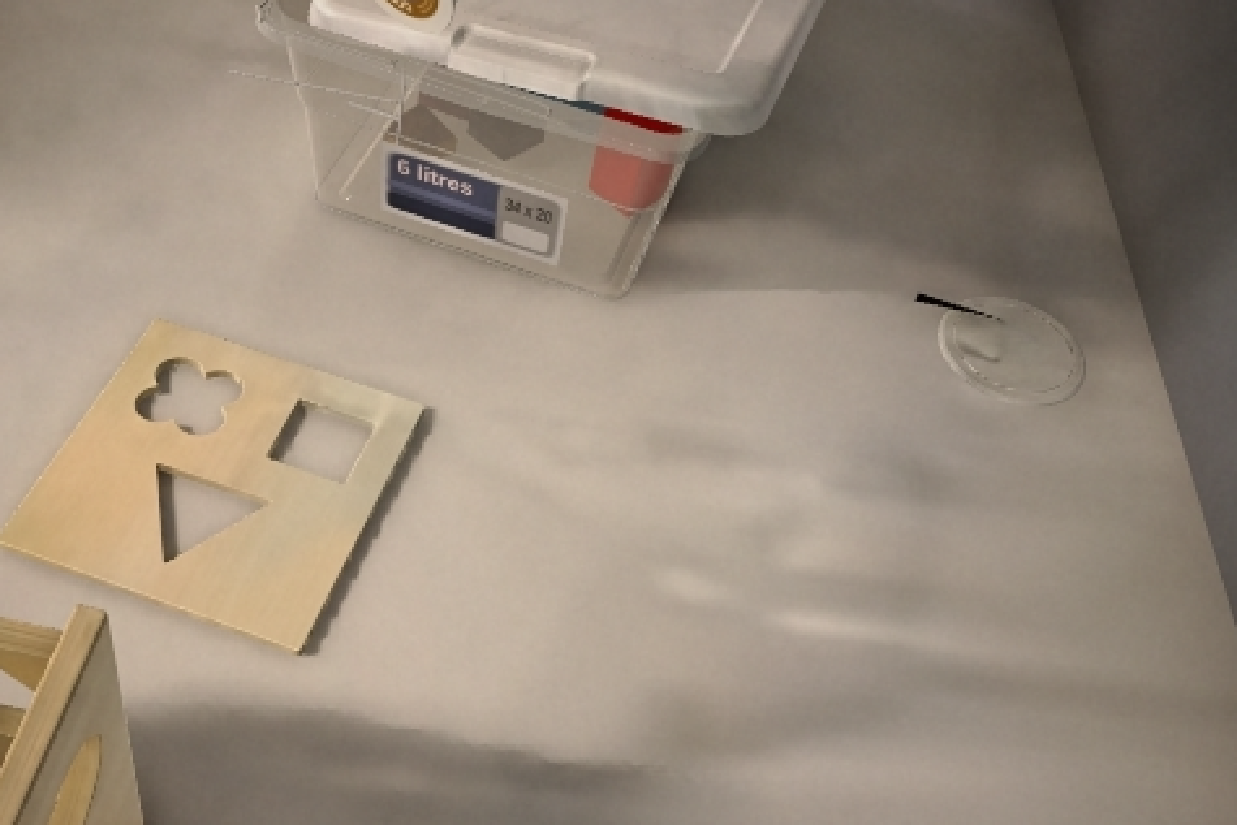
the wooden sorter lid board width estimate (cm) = 12.8
